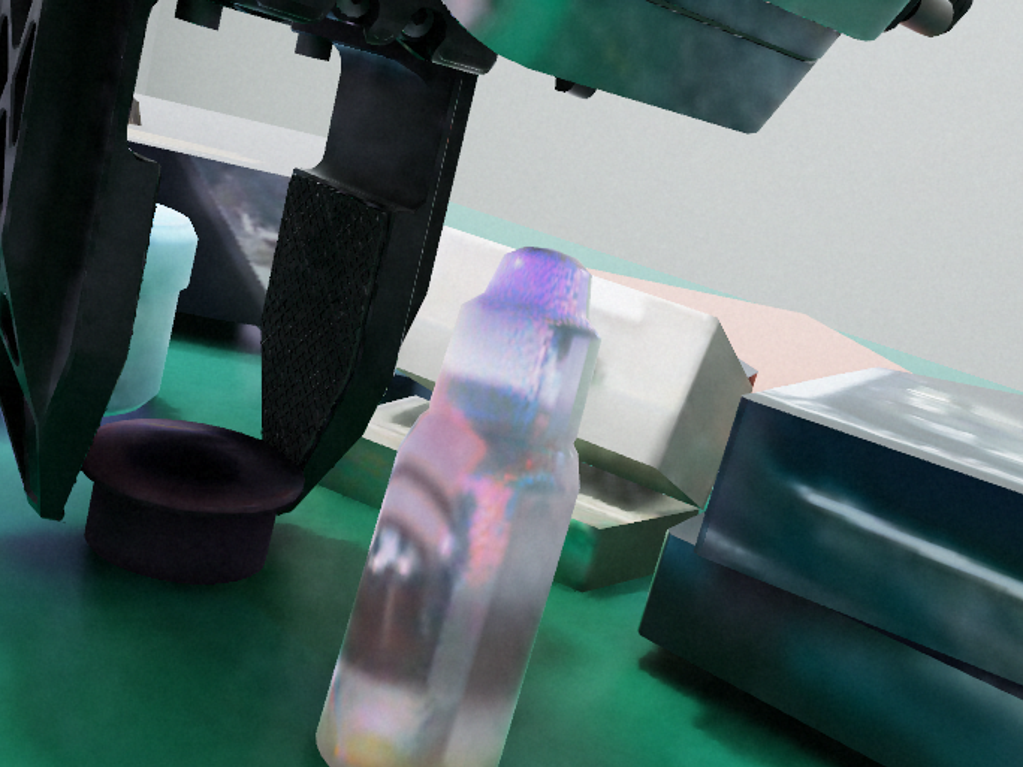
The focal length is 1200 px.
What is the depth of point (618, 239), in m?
1.63
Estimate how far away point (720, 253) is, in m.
1.53
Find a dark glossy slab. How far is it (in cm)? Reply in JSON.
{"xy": [935, 521], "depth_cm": 15.3}
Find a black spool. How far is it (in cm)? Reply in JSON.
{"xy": [186, 531], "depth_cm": 16.8}
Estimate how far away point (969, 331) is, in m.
1.35
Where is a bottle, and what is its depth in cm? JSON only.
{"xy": [418, 740], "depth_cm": 13.2}
